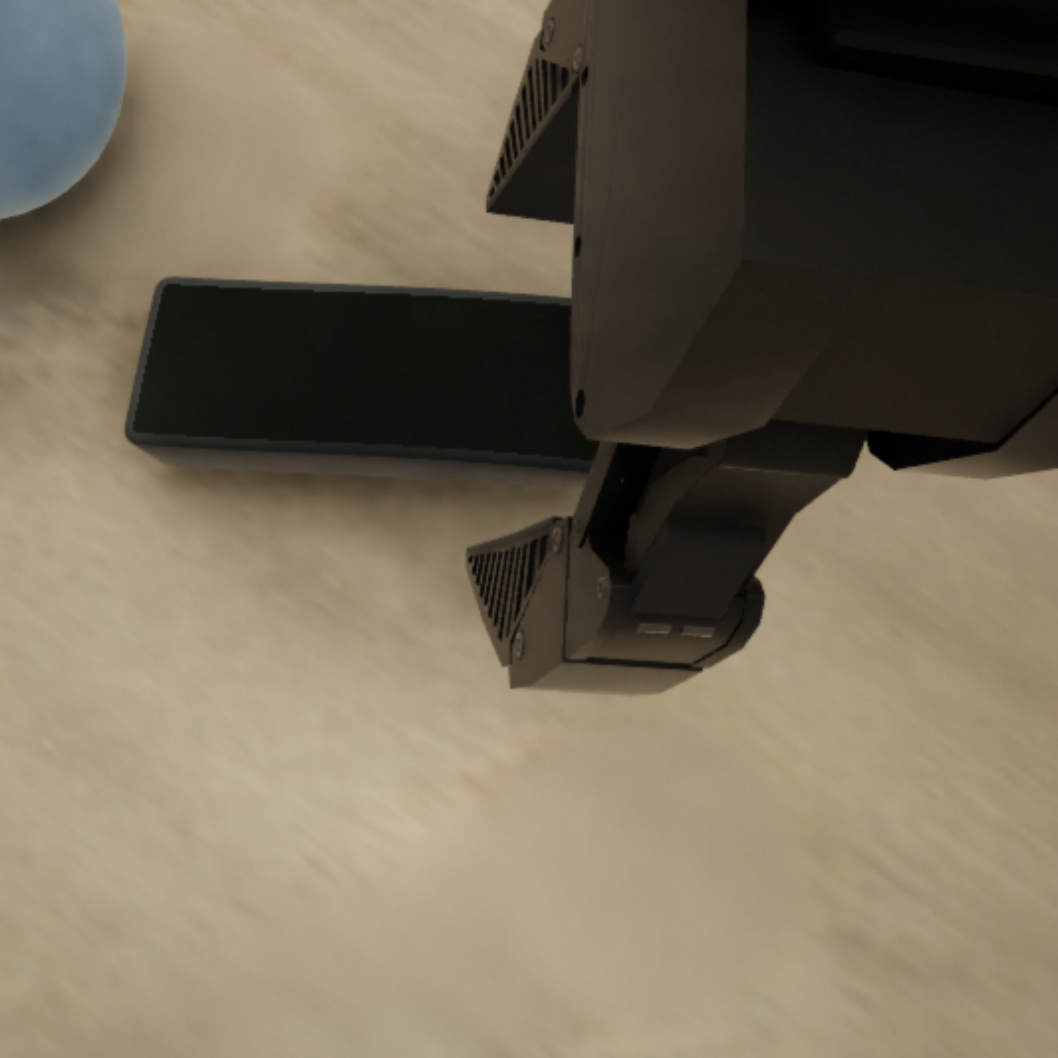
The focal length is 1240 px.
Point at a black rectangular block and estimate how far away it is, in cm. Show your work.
Pixel: (392, 354)
Endpoints: (359, 476), (371, 285)
Span in the image = √((371 - 359)² + (476 - 285)²) = 191 px
Actual span ≈ 4.8 cm
Depth = focal length · actual span / span in the image = 1240 · 4.8 / 191 = 31.2 cm
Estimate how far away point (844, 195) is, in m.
0.11
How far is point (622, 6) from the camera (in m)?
0.15
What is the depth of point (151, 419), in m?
0.29
